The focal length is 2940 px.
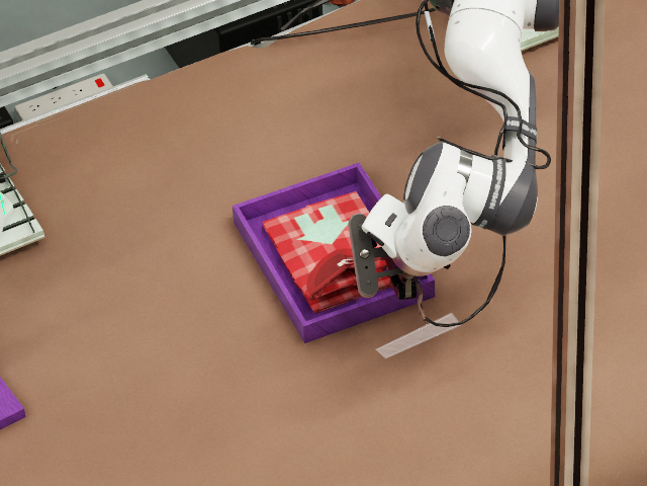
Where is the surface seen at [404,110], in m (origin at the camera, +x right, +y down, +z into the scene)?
(0.133, -0.216, 4.808)

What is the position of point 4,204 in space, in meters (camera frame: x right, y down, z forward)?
(-0.503, -0.061, 4.645)

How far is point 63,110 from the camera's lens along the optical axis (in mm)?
4843

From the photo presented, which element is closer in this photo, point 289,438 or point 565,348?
point 565,348

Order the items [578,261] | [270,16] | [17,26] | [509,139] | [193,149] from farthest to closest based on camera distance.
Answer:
[17,26] > [270,16] > [193,149] > [509,139] > [578,261]

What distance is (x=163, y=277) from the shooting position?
15.006 feet

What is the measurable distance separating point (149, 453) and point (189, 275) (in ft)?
1.172

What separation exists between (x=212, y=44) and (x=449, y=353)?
4.669 ft

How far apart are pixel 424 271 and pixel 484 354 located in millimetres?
237

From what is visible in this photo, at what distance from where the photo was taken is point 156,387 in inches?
174.00

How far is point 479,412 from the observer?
4.358 m

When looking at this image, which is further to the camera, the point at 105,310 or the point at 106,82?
the point at 106,82

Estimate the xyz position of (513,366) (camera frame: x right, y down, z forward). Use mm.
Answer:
(285, 185, 4418)

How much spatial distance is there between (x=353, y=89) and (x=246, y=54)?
0.656 ft

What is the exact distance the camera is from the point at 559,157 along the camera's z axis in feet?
11.848

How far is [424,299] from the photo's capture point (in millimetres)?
4512

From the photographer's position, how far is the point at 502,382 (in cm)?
439.6

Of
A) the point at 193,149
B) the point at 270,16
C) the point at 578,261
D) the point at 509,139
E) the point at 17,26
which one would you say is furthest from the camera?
the point at 17,26

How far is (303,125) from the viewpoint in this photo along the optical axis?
479.5cm

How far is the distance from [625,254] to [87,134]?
90.7 cm

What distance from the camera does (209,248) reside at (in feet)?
15.134

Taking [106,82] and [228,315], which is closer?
[228,315]

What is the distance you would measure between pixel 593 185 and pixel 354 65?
51.55 inches
